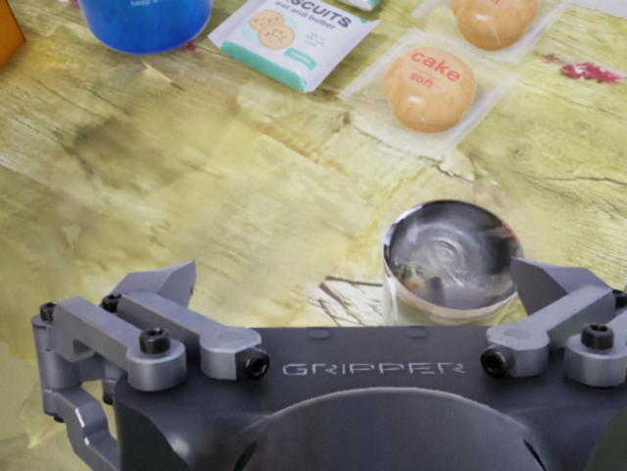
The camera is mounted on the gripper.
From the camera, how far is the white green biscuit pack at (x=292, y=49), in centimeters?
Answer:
About 49.7 cm.
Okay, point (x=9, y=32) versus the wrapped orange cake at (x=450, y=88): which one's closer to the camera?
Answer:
The wrapped orange cake at (x=450, y=88).
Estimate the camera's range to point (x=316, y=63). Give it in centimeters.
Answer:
About 49.4 cm.
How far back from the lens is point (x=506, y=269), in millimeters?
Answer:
About 348 mm.
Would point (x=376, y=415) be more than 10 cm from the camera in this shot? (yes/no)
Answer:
No.
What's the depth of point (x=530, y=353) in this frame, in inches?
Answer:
About 4.6 in.
